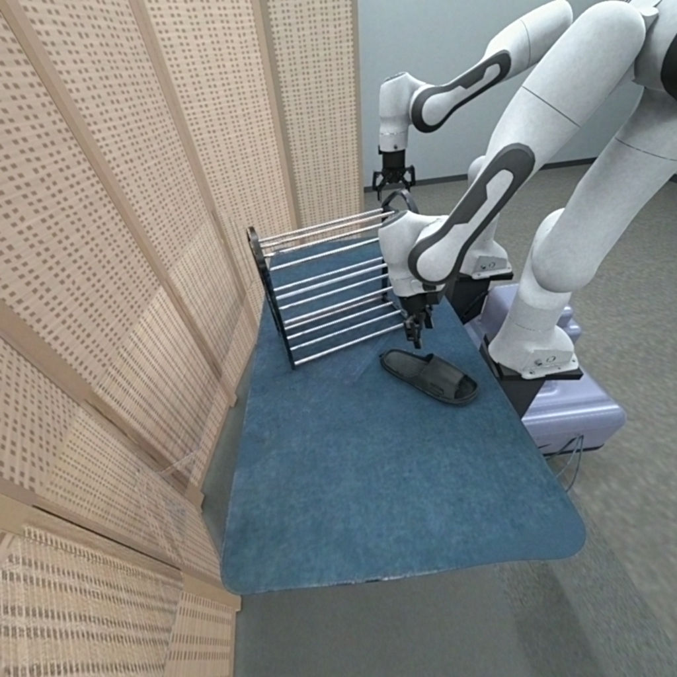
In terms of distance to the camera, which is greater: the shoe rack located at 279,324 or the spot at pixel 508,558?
shoe rack located at 279,324
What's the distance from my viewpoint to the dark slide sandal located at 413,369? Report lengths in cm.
86.2
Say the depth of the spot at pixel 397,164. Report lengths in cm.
94.7
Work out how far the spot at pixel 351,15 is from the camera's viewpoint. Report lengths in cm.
136.3
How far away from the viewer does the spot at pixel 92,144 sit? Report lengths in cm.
87.0
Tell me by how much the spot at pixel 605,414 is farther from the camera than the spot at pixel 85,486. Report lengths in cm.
47.8
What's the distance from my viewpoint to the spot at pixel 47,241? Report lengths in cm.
74.3
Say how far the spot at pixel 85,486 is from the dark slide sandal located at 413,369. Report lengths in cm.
81.2
